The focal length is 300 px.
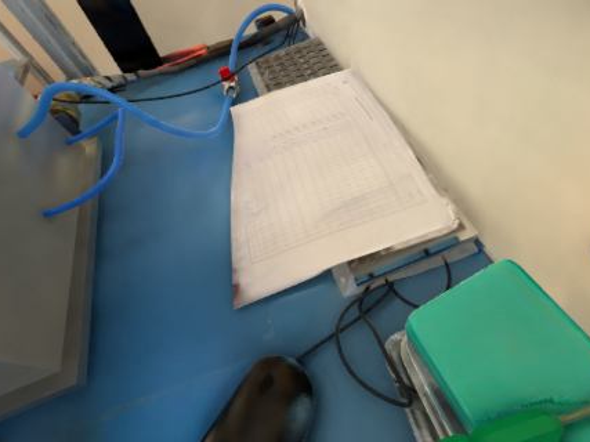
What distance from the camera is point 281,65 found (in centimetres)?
50.9

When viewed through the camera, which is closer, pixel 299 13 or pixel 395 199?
pixel 395 199

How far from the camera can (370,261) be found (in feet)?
0.944

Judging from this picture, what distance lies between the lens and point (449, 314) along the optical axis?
151 millimetres

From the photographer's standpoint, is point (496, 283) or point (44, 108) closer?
point (496, 283)

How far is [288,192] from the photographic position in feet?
1.155

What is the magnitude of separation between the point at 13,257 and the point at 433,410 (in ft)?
1.172

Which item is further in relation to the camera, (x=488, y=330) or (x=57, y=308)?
(x=57, y=308)

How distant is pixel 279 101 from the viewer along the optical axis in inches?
17.29

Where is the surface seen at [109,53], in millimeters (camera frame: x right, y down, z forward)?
(-329, -302, 569)

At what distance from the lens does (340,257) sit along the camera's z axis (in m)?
0.290

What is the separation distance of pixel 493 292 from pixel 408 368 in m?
0.075

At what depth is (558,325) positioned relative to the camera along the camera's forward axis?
0.138m

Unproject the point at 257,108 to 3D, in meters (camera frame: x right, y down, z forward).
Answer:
(-0.052, -0.164, 0.444)

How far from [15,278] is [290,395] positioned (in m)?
0.257

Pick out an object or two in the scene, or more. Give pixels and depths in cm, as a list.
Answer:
- green screwdriver (538, 421): 11.2 cm
- white log sheet (332, 205): 32.5 cm
- blue air hose (49, 91): 31.2 cm

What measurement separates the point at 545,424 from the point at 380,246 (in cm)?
18.5

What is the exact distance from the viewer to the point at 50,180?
371mm
